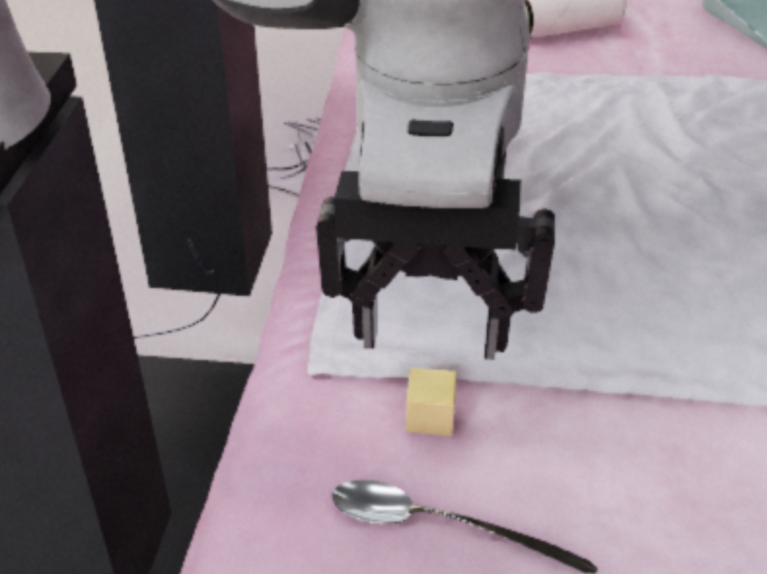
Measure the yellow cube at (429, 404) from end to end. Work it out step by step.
Physical size ~ 4.3 cm
Edges: (428, 433), (432, 369)
Size in pixels = sqrt((432 - 428)**2 + (433 - 369)**2) = 64 px
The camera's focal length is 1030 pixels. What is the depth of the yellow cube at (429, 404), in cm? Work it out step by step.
Depth = focal length * physical size / size in pixels = 1030 * 4.3 / 64 = 69.2 cm
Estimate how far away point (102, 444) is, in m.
0.875
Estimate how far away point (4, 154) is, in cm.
67.9
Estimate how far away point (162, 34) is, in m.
1.132
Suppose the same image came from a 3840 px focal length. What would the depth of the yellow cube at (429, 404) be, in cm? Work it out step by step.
Depth = focal length * physical size / size in pixels = 3840 * 4.3 / 64 = 258.0 cm
